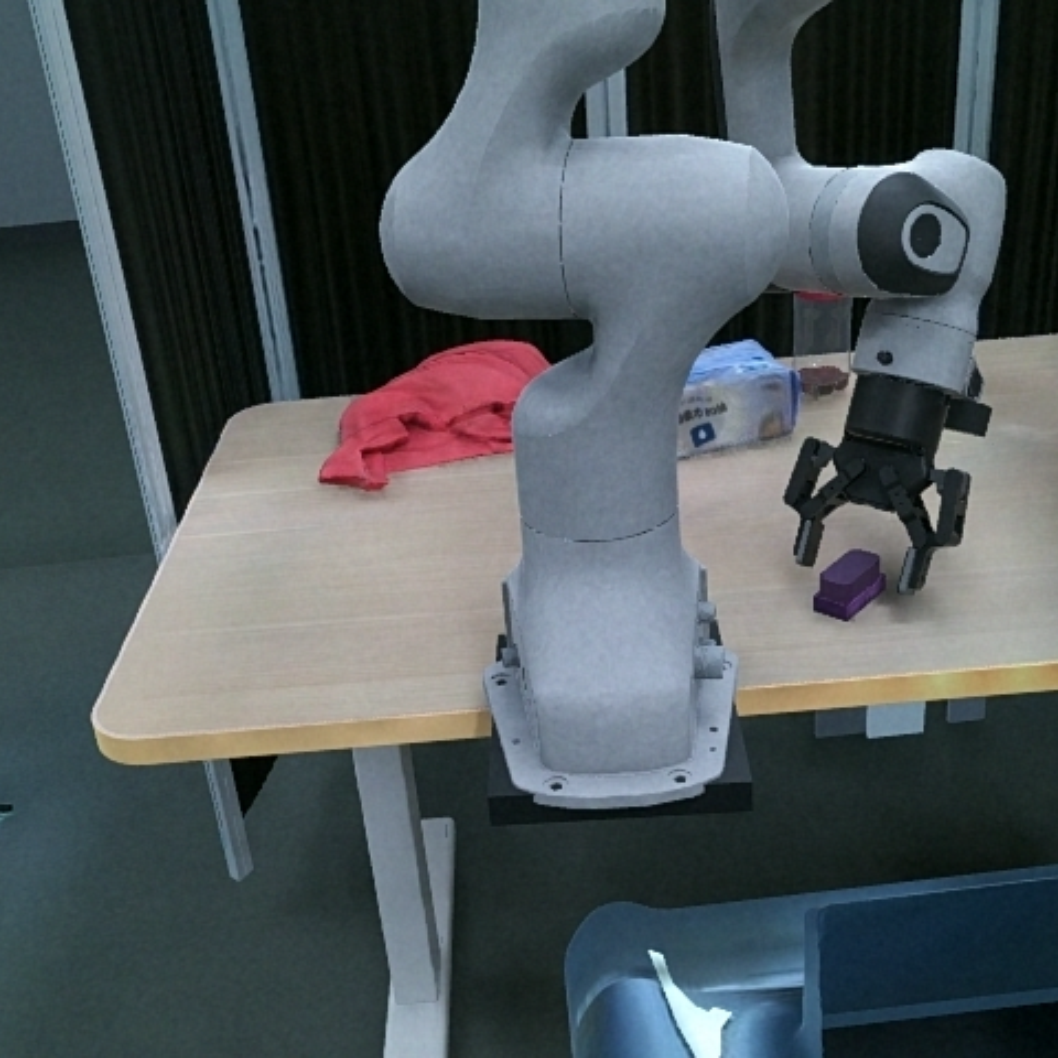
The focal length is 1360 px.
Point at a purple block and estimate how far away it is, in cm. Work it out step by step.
Position in the image: (856, 580)
Edge pixels: (816, 612), (879, 558)
Size in the image = √((879 − 816)² + (612 − 558)²) = 83 px
Actual size ≈ 6.8 cm
Distance = focal length × actual size ÷ size in the image = 1360 × 6.8 ÷ 83 = 111.4 cm
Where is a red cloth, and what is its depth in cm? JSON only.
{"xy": [419, 430], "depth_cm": 146.2}
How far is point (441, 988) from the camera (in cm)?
157.6
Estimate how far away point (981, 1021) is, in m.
1.32
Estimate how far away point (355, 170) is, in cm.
182.1
